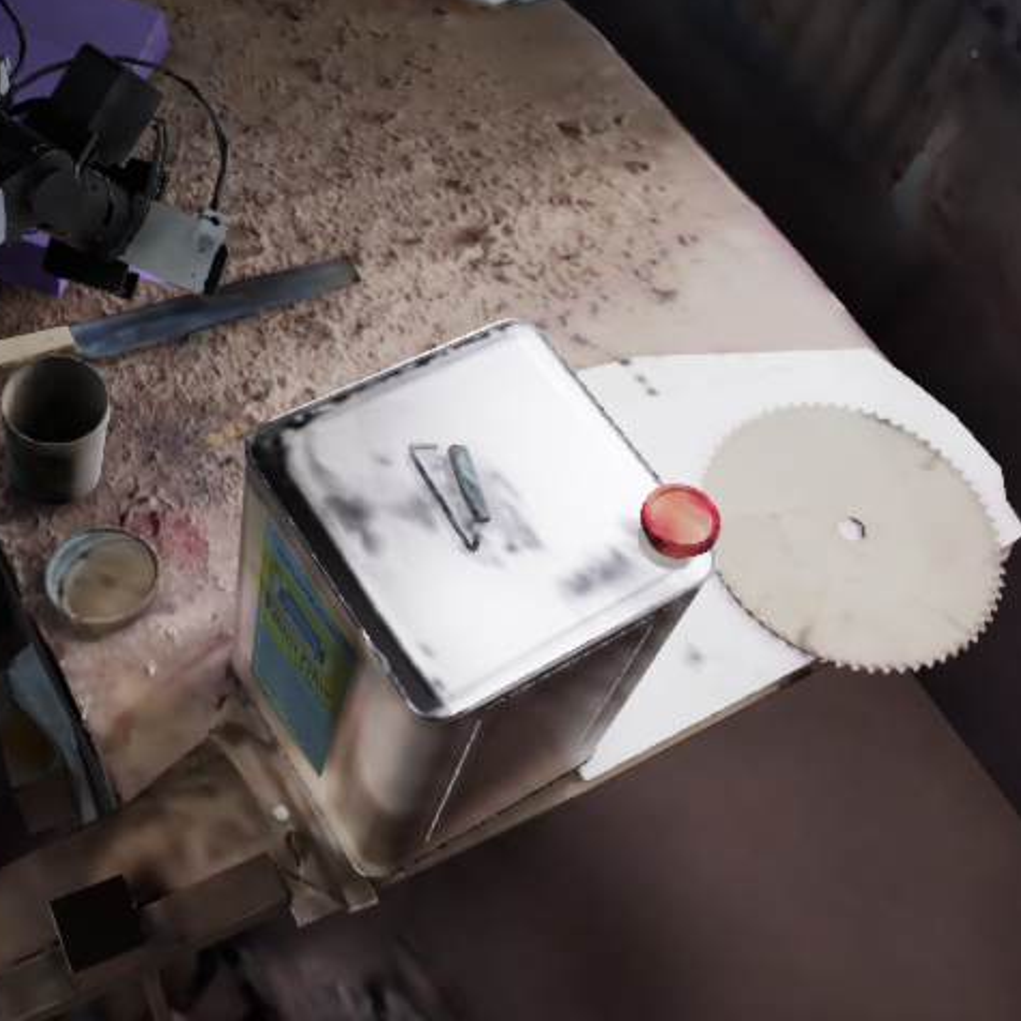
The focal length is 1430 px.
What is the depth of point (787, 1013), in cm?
205.4
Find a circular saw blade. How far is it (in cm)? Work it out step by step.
Position in the image: (908, 620)
Opposite edges: (716, 451), (984, 623)
Size in pixels = √((984 − 716)² + (623 − 451)²) = 318 px
Actual size ≈ 29.3 cm
Distance from the camera = focal length × actual size ÷ size in pixels = 1430 × 29.3 ÷ 318 = 131.8 cm
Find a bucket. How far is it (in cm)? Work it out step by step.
Position in the image: (61, 424)
Opposite edges: (54, 354), (54, 504)
Size in pixels = 504 − 354 = 150 px
Actual size ≈ 13.4 cm
Distance from the camera = focal length × actual size ÷ size in pixels = 1430 × 13.4 ÷ 150 = 127.7 cm
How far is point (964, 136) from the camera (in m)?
1.86
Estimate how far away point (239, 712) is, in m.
1.19
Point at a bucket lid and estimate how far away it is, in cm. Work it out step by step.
Position in the image: (102, 587)
Opposite edges: (45, 580), (160, 580)
Size in pixels = 160 − 45 = 115 px
Actual size ≈ 9.8 cm
Distance from the camera = focal length × actual size ÷ size in pixels = 1430 × 9.8 ÷ 115 = 121.9 cm
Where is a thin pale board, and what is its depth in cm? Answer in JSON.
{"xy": [684, 398], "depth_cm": 142.9}
